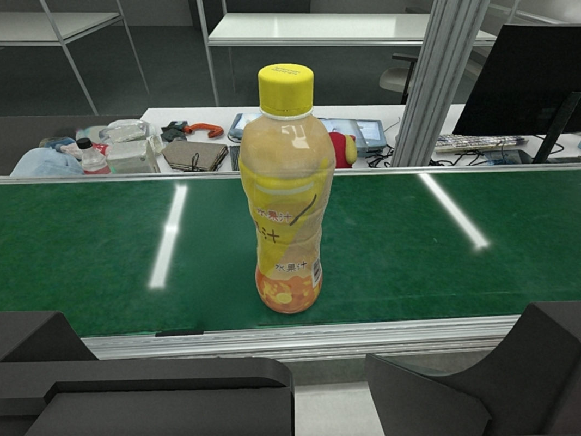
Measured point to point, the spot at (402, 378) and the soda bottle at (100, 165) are 84.0 centimetres apart.
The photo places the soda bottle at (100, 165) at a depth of 73.6 centimetres.
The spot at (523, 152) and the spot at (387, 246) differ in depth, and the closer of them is the spot at (387, 246).
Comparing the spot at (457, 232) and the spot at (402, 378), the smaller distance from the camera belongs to the spot at (402, 378).
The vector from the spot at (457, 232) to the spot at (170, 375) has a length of 41.1 centimetres.
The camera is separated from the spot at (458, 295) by 30.5 centimetres.
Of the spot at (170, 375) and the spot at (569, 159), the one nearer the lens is the spot at (170, 375).
